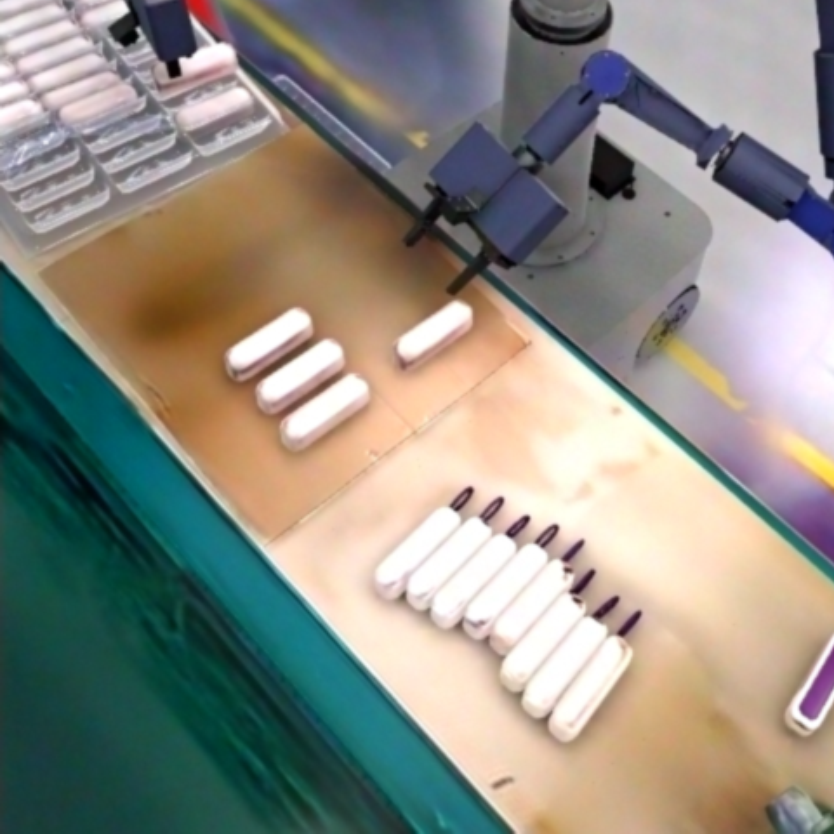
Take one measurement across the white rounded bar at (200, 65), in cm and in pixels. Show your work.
True size ≈ 10.8 cm
Edge pixels: (152, 81), (236, 55)
Size in pixels = √((236 - 152)² + (81 - 55)²) = 88 px
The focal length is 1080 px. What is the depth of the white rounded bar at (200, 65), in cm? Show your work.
Distance = focal length · true size / size in pixels = 1080 · 10.8 / 88 = 132.5 cm
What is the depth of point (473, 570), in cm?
108.3
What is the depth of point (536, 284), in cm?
197.1
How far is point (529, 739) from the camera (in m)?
1.03
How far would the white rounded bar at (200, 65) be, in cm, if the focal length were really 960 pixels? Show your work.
Distance = focal length · true size / size in pixels = 960 · 10.8 / 88 = 117.8 cm
